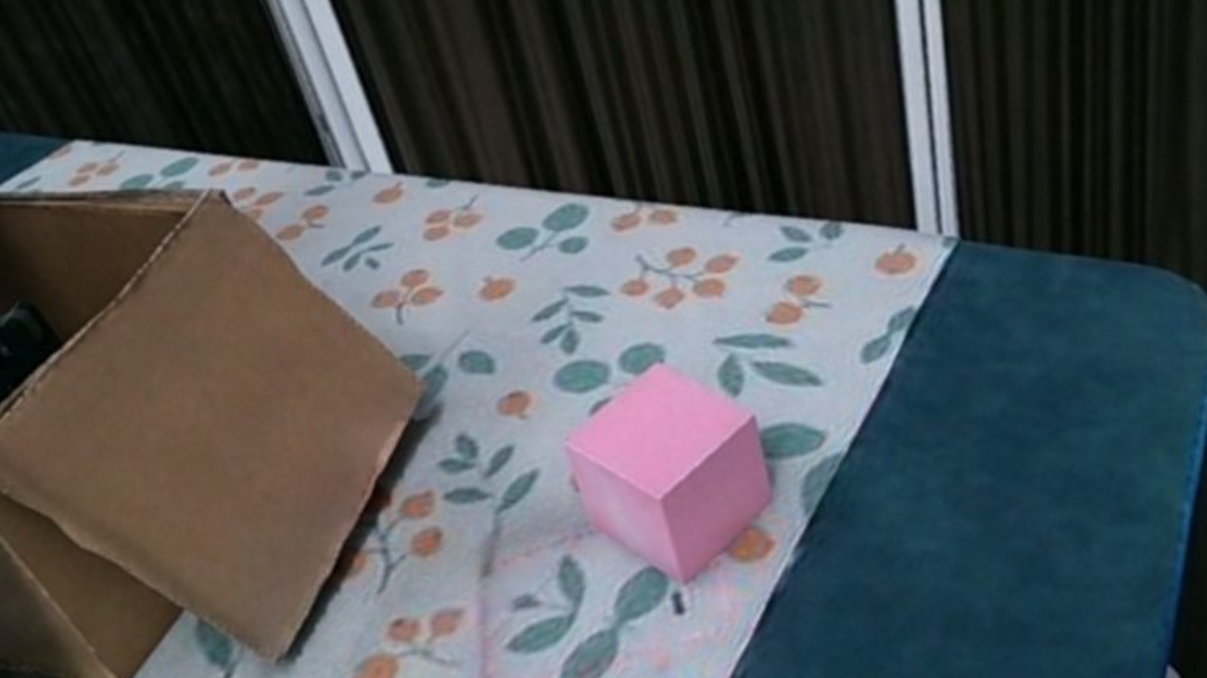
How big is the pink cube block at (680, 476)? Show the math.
Actual size ~ 9.2 cm
Opposite edges: (608, 402), (736, 535)
Size in pixels = sqrt((736 - 608)**2 + (535 - 402)**2) = 185 px
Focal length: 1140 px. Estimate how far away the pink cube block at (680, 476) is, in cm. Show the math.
Distance from the camera = focal length * actual size / size in pixels = 1140 * 9.2 / 185 = 56.7 cm
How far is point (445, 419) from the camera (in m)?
0.69
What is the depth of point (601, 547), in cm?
58.5
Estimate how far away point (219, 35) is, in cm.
170.3
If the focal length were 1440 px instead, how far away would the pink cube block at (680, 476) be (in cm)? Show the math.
Distance from the camera = focal length * actual size / size in pixels = 1440 * 9.2 / 185 = 71.6 cm
